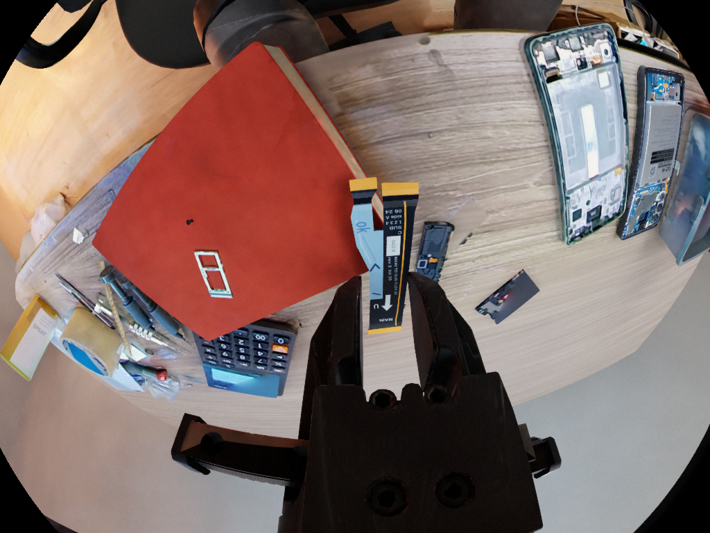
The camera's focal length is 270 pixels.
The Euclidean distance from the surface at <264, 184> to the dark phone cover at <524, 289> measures 224 mm.
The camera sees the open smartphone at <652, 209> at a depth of 145 mm.
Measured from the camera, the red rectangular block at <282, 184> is 109 mm away.
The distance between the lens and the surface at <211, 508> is 433 mm.
